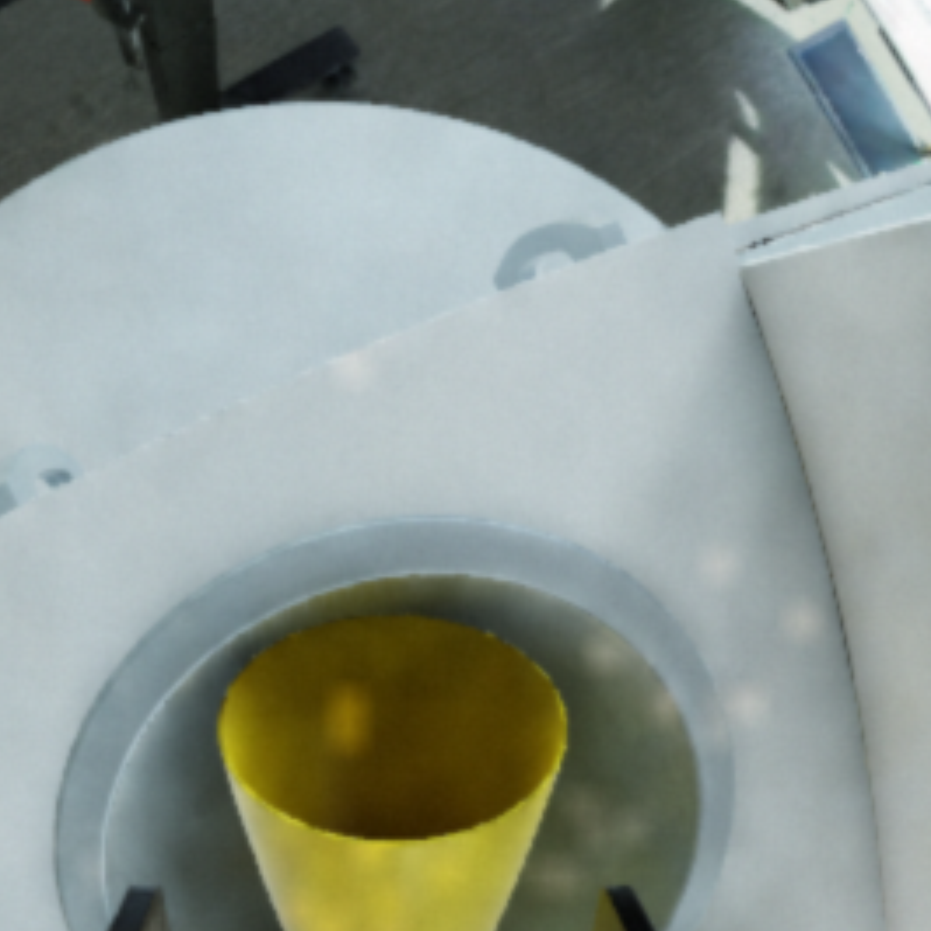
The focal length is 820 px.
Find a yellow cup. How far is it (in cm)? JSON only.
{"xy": [379, 813], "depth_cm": 23.5}
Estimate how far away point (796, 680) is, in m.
0.19
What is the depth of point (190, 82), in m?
0.91
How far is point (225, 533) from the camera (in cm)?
16.0
